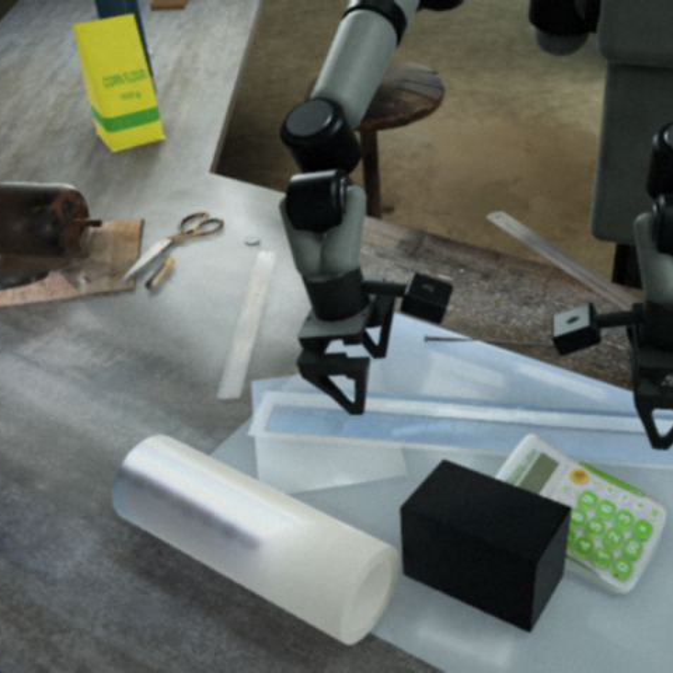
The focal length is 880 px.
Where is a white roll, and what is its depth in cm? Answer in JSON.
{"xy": [187, 499], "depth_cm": 75.6}
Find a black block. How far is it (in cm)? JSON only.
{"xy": [478, 564], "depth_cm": 71.0}
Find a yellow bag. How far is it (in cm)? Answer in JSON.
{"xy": [104, 49], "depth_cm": 143.0}
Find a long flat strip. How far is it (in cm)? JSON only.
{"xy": [512, 436], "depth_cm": 90.4}
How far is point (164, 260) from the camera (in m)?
1.19
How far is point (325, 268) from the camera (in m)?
0.82
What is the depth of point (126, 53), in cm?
144.6
